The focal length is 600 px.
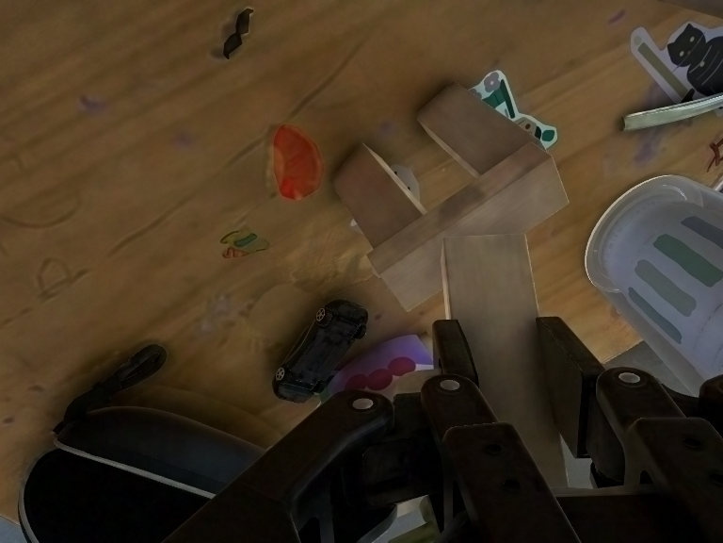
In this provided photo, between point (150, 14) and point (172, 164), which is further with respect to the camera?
point (172, 164)

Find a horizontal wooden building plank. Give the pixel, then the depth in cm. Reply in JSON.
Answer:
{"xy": [496, 206], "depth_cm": 21.8}

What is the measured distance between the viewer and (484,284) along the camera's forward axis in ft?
0.565

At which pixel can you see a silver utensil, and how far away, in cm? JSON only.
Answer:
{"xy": [688, 107], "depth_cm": 33.0}

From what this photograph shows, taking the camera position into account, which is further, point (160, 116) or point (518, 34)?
point (518, 34)

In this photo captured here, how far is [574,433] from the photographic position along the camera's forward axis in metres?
0.137

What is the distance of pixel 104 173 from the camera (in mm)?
257

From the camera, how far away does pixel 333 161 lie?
28.9cm

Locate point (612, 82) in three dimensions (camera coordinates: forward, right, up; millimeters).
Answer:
(316, 133, 100)

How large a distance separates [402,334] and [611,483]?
0.804 feet

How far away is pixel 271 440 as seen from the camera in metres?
0.385

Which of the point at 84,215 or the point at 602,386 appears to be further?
the point at 84,215

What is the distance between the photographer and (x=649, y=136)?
0.345m

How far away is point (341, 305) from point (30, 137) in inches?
6.36

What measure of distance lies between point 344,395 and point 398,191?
13.9cm

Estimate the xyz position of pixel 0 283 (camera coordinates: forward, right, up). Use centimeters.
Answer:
(26.9, -16.2, -0.5)

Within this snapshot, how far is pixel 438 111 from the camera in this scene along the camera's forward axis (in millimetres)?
277

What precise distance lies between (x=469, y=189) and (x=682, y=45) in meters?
0.183

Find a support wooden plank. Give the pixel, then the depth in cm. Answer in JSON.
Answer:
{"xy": [374, 181], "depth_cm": 26.3}

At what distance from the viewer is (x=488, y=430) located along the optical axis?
9.9 centimetres
